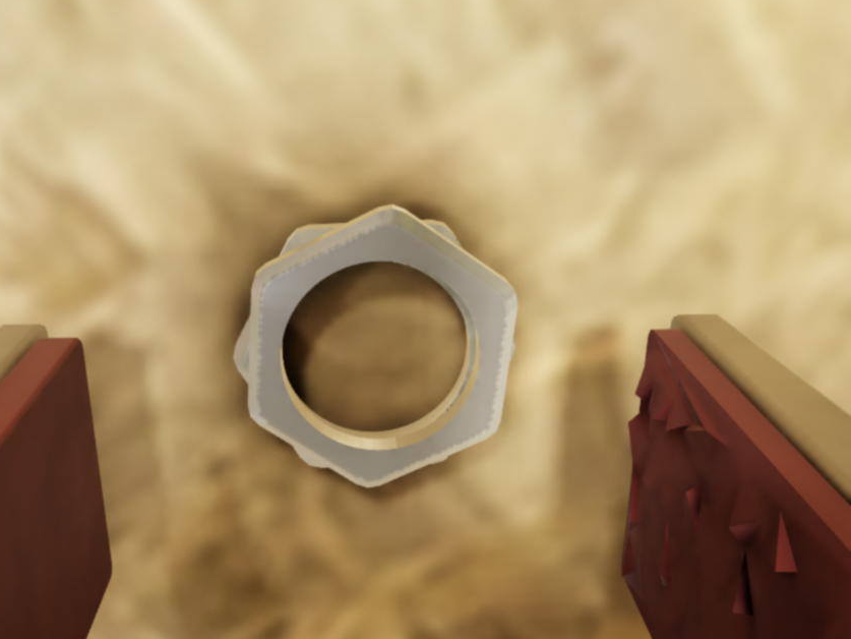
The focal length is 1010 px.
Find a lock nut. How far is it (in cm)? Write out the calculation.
Pixel: (468, 427)
Edge pixels: (249, 413), (510, 284)
Size in the image = sqrt((510 - 249)^2 + (413 - 284)^2) = 291 px
Physical size ≈ 2.8 cm
Depth = focal length * physical size / size in the image = 1010 * 2.8 / 291 = 9.7 cm
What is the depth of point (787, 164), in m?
0.098
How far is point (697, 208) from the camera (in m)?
0.100
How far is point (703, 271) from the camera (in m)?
0.102
